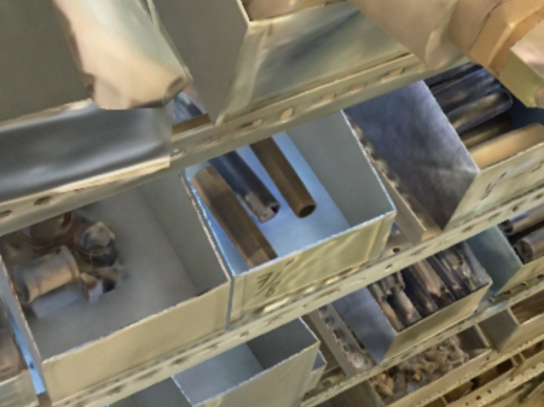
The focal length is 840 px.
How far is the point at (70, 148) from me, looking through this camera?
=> Around 29.3 cm.
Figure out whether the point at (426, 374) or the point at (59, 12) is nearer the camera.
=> The point at (59, 12).
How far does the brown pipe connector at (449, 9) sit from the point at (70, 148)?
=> Around 13.6 cm.
